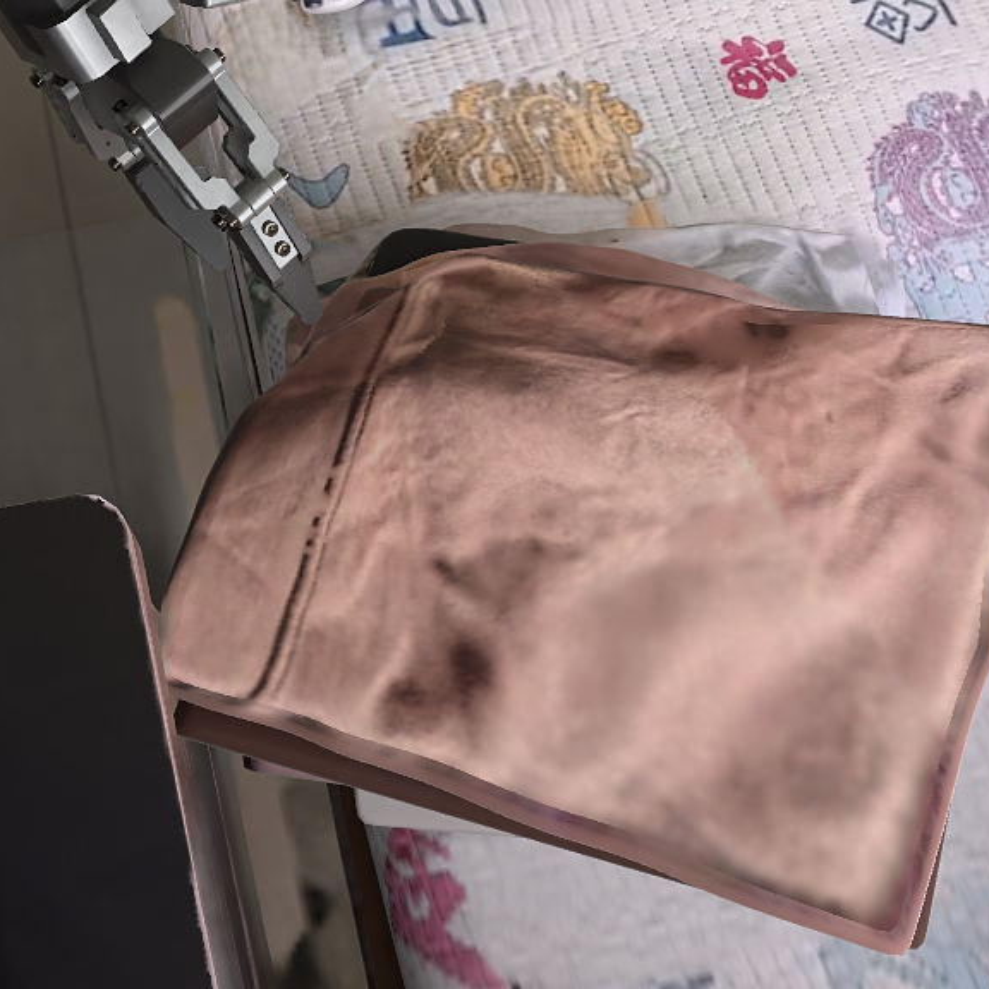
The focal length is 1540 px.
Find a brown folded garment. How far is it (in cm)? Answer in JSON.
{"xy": [711, 668], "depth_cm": 64.1}
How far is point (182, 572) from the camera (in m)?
0.67
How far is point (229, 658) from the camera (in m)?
0.66
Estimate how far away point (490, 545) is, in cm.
66.1
